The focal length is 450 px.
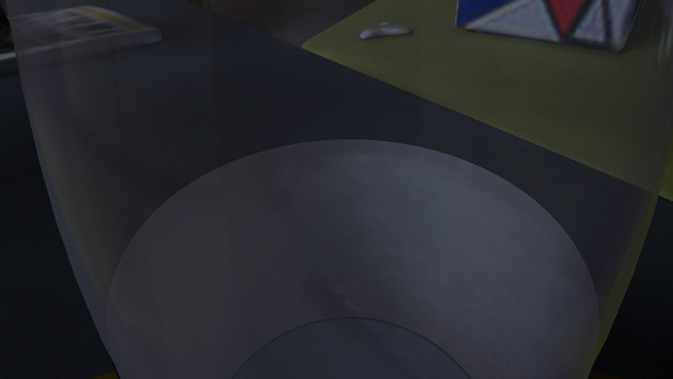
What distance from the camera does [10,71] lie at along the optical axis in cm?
51.4

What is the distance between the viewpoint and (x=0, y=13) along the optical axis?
20.71 inches

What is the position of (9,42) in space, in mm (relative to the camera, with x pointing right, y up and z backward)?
(-417, 187, -571)

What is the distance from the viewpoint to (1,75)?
510 mm

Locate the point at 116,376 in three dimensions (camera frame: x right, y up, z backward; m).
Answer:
(-0.041, -0.034, -0.083)

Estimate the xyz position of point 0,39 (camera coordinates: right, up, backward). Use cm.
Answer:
(-39.7, 17.6, -52.9)

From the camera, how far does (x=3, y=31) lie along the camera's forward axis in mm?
528

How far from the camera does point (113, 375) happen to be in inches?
3.27

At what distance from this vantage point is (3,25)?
52.7 cm

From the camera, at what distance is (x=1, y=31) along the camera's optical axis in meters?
0.524

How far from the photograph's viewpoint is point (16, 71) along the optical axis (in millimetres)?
518

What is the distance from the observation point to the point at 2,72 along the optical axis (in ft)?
1.671
